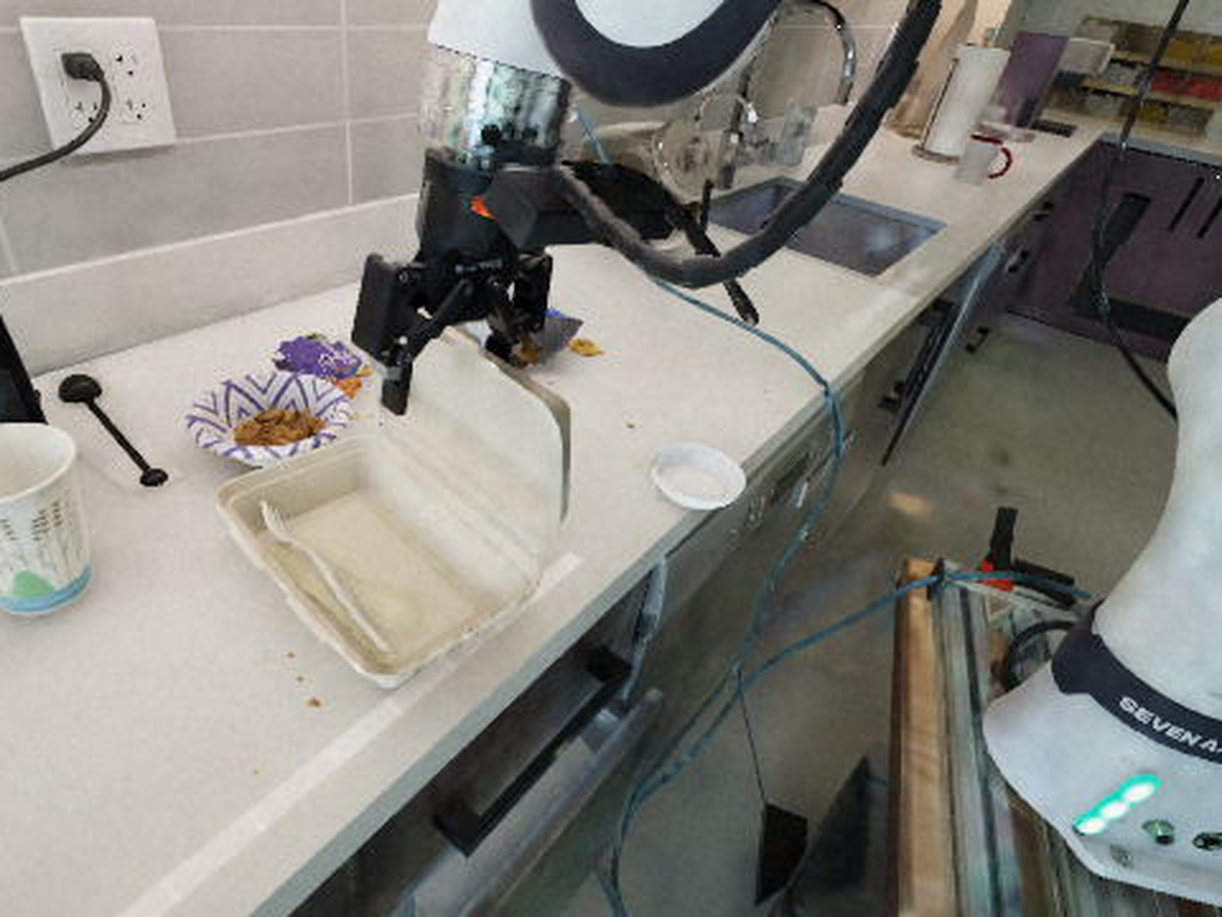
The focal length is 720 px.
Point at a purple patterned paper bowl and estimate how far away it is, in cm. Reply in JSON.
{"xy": [222, 416], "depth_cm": 69.1}
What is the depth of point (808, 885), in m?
1.029
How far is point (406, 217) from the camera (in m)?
1.038
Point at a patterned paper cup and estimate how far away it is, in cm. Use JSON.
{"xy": [26, 526], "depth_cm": 45.9}
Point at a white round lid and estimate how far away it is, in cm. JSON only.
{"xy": [719, 475], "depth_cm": 73.7}
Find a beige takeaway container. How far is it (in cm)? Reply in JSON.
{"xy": [451, 515], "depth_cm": 59.0}
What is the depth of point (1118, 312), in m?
0.827
